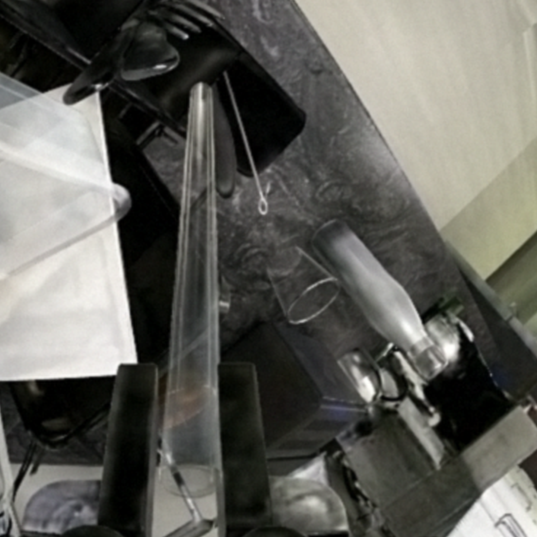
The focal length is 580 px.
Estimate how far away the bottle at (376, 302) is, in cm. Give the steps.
Physical size ≈ 6.3 cm
Opposite edges: (362, 315), (398, 284)
Size in the image = √((398 - 362)² + (315 - 284)²) = 48 px
Depth = focal length × physical size / size in the image = 580 × 6.3 / 48 = 76.1 cm
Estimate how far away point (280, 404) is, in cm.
84.7
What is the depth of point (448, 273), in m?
1.240
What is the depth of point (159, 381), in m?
0.678
